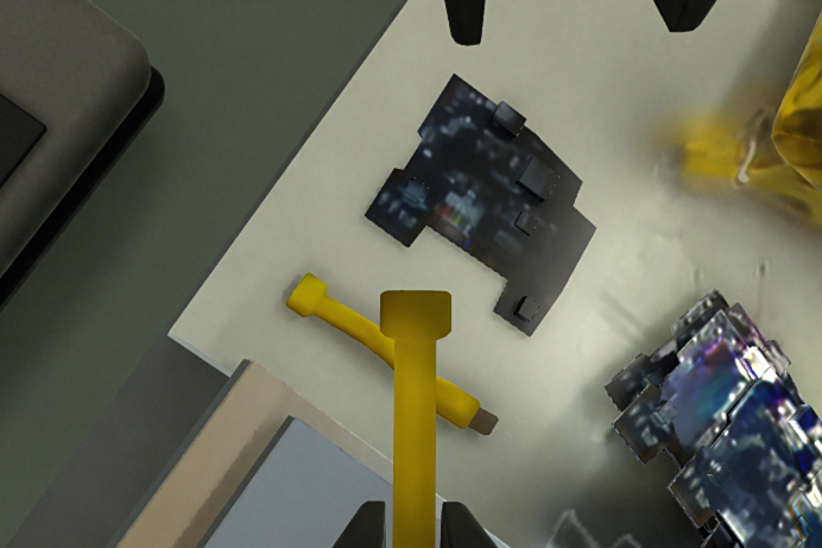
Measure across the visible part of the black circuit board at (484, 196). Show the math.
True size ≈ 5.8 cm
Edges: (416, 148), (578, 262)
Size in pixels = √((578 - 416)² + (262 - 148)²) = 198 px
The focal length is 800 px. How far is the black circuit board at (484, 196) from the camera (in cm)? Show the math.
Distance = focal length × true size / size in pixels = 800 × 5.8 / 198 = 23.4 cm
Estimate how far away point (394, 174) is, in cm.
22.0
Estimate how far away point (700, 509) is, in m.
0.218
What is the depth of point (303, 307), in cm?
20.8
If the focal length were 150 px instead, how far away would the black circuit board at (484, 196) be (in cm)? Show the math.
Distance = focal length × true size / size in pixels = 150 × 5.8 / 198 = 4.4 cm
